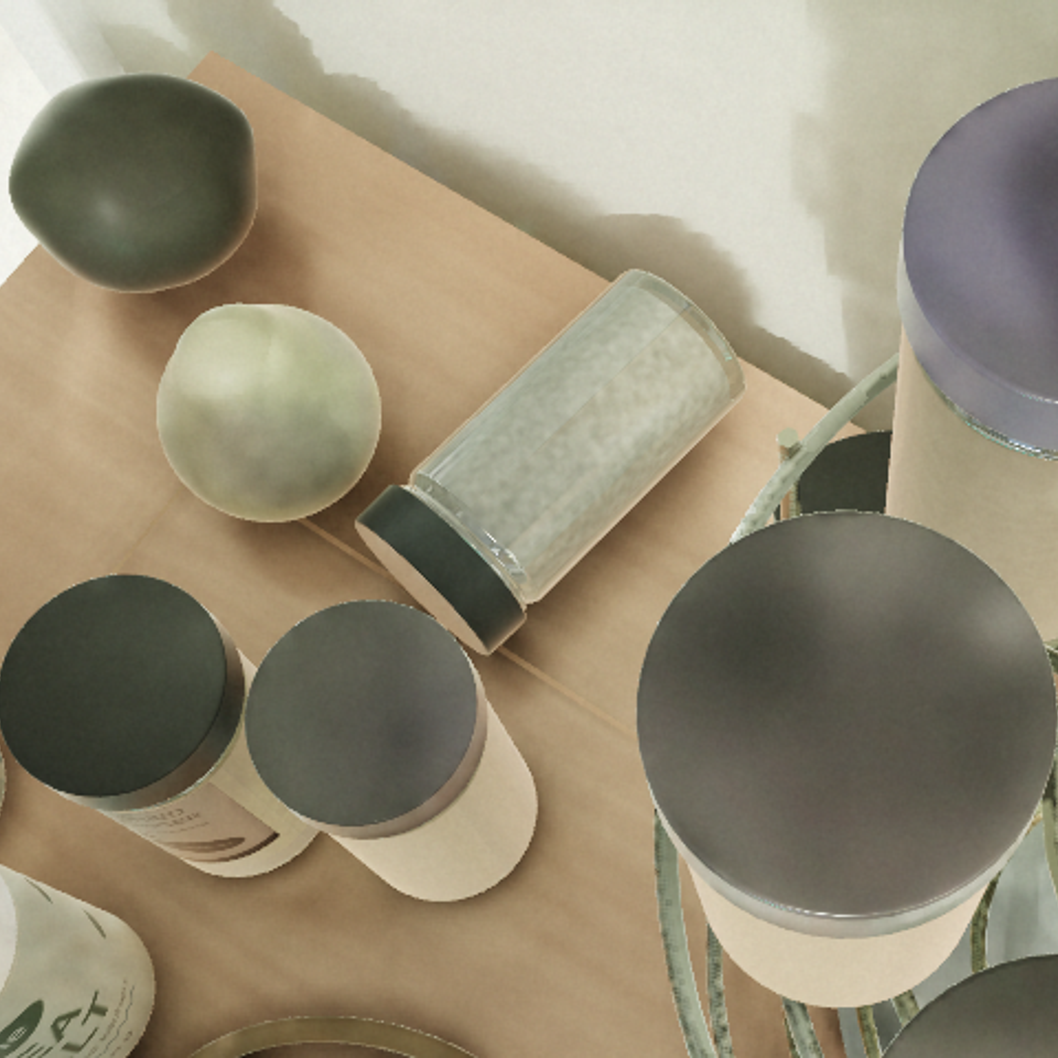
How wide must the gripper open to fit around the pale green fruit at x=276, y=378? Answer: That'd be about 0.051 m.
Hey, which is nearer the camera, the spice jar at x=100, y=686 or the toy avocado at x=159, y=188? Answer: The spice jar, by the look of it.
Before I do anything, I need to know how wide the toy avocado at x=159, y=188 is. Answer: 0.058 m or so.
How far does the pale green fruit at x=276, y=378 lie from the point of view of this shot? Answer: It's roughly 0.403 m from the lens.
